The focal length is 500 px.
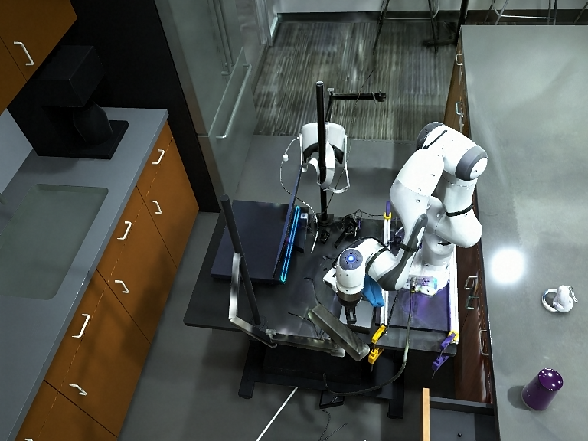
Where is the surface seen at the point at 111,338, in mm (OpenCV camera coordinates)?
(-842, 542, 2291)

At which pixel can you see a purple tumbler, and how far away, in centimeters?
[547, 377], 145.0 centimeters

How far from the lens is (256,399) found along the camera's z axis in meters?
2.563

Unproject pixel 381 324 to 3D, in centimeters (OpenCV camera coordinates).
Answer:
(31.8, 37.6, 180.1)

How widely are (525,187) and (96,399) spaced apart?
2.080 m

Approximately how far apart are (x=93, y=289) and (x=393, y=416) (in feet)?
4.879

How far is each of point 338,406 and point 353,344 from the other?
1.494 meters

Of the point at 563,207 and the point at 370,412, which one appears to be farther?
the point at 370,412

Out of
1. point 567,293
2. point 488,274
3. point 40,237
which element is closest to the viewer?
point 567,293

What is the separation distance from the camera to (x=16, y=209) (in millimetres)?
2291

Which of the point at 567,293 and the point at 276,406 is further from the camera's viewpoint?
the point at 276,406

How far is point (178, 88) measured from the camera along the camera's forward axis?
2.579 m

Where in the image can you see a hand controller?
[560, 305]

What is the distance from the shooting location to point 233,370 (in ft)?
8.768

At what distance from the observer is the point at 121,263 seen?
7.662 feet

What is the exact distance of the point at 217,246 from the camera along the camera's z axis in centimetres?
215.7

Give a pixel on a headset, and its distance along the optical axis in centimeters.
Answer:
[333,140], 204.2 centimeters

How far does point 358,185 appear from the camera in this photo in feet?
11.245

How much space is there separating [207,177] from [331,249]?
50.26 inches

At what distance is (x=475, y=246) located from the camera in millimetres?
2156
